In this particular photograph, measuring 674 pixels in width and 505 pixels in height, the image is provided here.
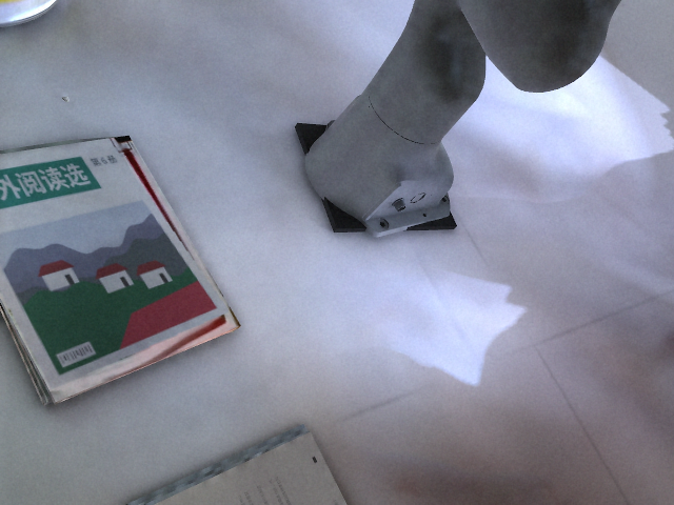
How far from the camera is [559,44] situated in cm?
60.5

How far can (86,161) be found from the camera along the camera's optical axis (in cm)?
72.1

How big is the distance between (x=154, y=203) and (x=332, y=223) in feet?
0.752

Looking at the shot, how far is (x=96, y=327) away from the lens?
2.065ft

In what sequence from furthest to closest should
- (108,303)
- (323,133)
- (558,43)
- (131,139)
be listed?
(323,133) → (131,139) → (108,303) → (558,43)

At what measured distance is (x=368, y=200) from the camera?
85.6cm

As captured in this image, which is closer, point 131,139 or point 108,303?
point 108,303

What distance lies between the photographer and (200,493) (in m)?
0.598

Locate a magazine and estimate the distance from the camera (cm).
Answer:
(123, 310), 65.1 cm

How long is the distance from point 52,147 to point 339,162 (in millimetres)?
328

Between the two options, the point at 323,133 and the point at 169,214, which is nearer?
the point at 169,214

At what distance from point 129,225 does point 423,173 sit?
14.30 inches

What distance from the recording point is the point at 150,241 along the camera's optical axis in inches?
27.76

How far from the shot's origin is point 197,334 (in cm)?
67.4

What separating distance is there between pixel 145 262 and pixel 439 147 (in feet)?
1.310

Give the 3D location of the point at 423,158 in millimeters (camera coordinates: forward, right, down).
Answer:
(831, 105, -114)

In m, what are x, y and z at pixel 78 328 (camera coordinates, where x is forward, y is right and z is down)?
(0.621, -0.234, 0.069)

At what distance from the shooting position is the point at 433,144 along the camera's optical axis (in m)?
0.813
